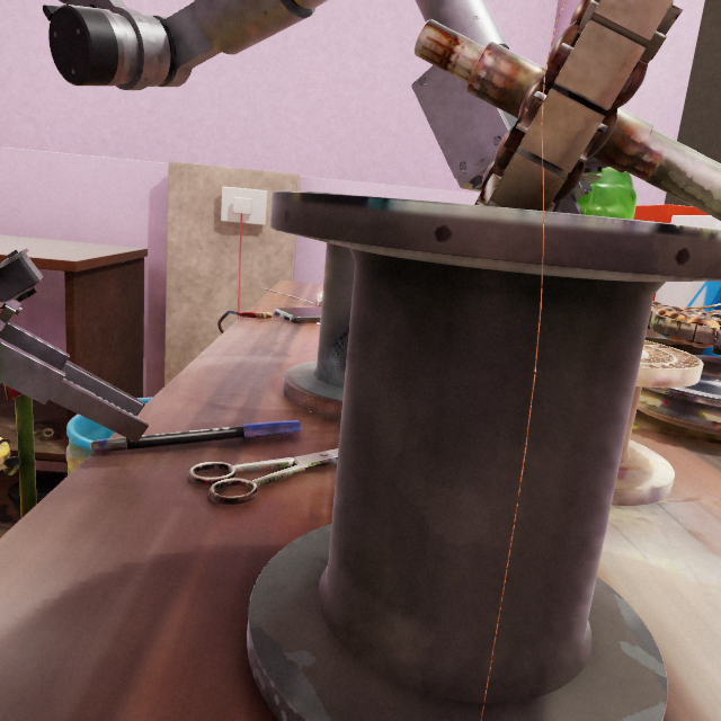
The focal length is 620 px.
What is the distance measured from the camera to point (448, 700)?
0.637 ft

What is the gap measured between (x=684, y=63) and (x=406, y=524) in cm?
198.8

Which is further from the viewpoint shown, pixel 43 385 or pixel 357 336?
pixel 43 385

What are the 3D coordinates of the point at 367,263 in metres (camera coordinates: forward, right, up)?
(0.194, 0.002, 0.030)

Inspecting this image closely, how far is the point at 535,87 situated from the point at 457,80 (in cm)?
22.8

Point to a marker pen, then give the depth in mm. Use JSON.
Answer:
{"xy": [215, 434], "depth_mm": 418}

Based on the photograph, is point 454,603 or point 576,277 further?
point 454,603

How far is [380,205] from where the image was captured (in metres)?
0.15

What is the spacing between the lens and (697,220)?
2.752 ft

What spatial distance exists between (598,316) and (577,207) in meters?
0.30

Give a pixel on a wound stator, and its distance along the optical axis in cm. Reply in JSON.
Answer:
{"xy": [708, 334], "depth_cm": 51.6}

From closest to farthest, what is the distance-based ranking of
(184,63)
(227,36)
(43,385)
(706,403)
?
1. (43,385)
2. (706,403)
3. (227,36)
4. (184,63)

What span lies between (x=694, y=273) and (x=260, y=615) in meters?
0.18

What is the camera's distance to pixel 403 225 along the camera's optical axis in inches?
5.70

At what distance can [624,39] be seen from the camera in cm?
14.0

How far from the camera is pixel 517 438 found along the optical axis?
177 millimetres

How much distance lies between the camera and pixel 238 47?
55.1 centimetres

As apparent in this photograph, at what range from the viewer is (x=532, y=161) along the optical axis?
0.15 metres

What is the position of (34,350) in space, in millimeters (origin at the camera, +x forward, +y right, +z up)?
(378, -199, 6)

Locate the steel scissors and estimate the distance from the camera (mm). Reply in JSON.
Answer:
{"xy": [297, 465], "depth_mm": 385}
